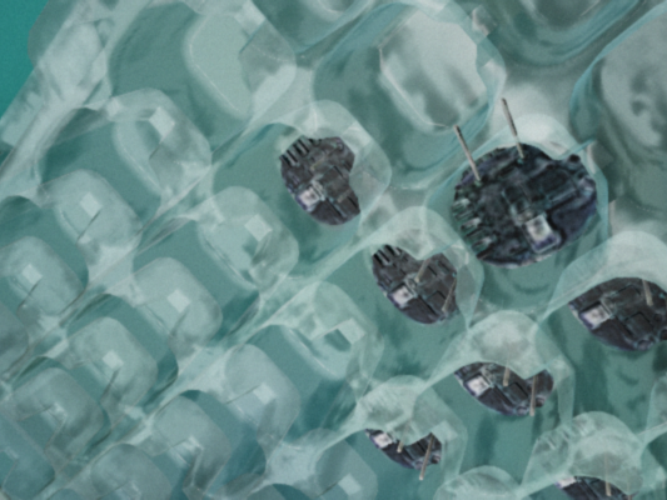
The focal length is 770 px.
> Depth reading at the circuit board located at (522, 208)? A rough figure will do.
13 cm
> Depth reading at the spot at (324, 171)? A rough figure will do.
17 cm
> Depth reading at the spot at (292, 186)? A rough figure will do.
18 cm
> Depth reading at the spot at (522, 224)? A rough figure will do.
13 cm
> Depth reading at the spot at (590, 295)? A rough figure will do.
16 cm
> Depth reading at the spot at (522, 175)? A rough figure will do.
14 cm
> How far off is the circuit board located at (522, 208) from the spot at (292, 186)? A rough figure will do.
6 cm
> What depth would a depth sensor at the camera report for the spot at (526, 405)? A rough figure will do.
18 cm
